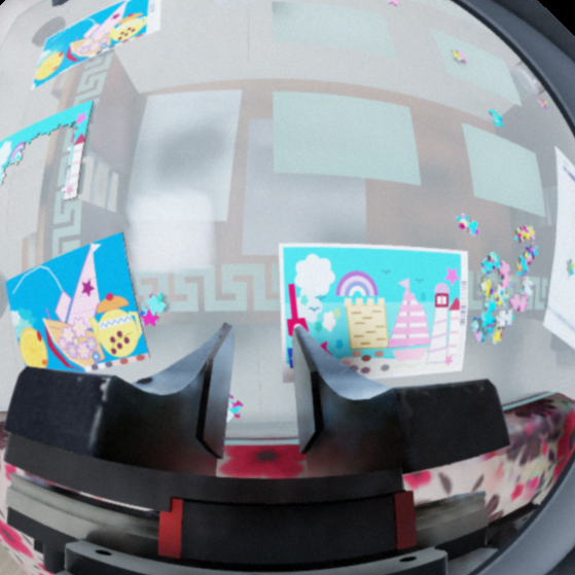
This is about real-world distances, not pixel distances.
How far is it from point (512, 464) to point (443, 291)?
14.29 inches

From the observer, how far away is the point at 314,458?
93mm

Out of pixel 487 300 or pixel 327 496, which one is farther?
pixel 487 300

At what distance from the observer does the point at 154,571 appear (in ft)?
0.06

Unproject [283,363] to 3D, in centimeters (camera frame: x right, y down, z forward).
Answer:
(-0.3, 5.5, 20.0)

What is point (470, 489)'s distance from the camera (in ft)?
0.90

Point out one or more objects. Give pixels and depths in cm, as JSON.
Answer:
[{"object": "white printed paper sheet", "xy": [568, 244], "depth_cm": 22.1}, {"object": "blue picture card", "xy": [145, 23], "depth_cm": 18.2}]

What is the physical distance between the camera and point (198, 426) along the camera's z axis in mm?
76

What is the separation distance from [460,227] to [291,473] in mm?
342

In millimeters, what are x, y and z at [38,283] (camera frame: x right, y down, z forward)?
(-223, -10, 186)

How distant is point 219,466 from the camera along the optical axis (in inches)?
12.81

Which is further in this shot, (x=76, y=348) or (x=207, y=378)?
(x=76, y=348)

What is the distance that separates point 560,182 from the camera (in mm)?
219

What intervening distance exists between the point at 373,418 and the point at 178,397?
0.148ft

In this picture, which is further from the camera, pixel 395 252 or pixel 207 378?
pixel 395 252

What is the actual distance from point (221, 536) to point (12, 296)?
0.31 meters

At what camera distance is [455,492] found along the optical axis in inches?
10.77

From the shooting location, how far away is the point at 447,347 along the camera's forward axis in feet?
0.69
